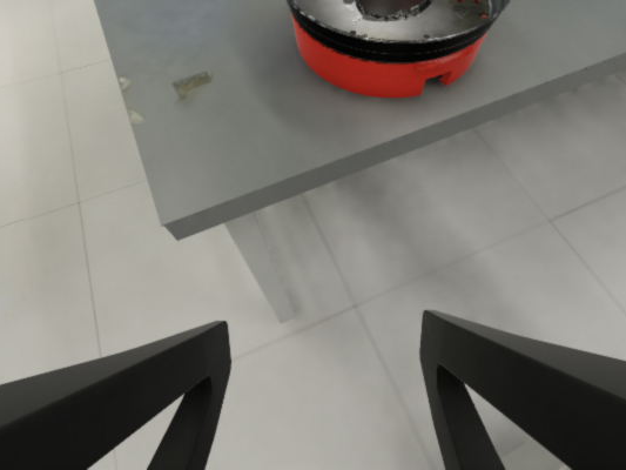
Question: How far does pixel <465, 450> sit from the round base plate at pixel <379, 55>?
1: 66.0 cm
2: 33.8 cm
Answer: 2: 33.8 cm

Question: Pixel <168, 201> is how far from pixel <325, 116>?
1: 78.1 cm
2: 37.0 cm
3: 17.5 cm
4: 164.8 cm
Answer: 3: 17.5 cm

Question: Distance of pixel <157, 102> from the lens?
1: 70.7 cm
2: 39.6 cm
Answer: 2: 39.6 cm

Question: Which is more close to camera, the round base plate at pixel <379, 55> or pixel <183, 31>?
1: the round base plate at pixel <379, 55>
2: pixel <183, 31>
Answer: 1: the round base plate at pixel <379, 55>

